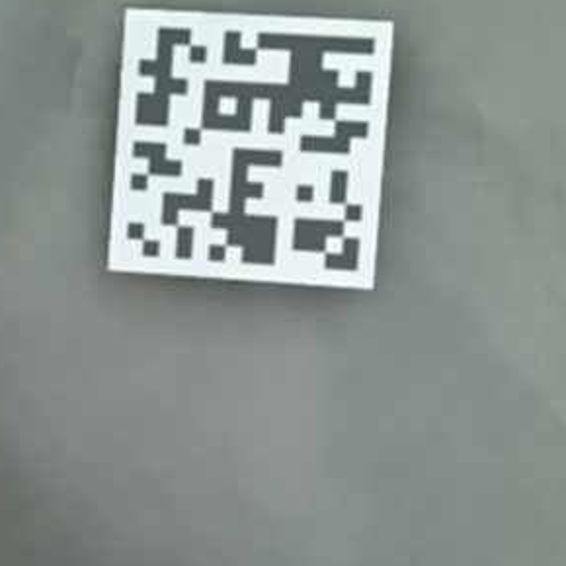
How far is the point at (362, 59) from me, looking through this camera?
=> about 16.4 cm
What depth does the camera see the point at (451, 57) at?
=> about 16.7 cm
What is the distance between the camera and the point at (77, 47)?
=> about 16.8 cm
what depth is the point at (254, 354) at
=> about 16.8 cm
